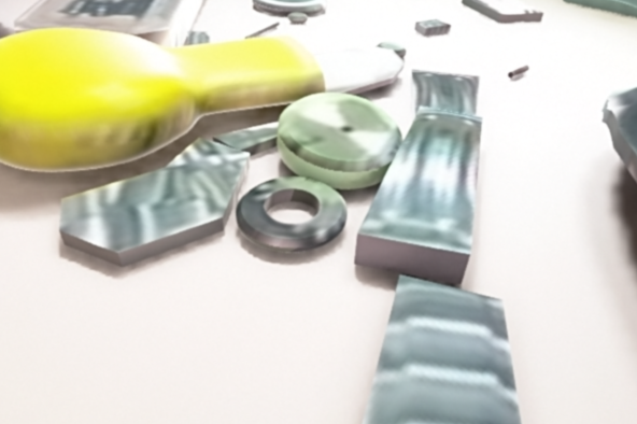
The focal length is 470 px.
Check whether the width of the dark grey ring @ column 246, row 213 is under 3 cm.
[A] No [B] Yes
B

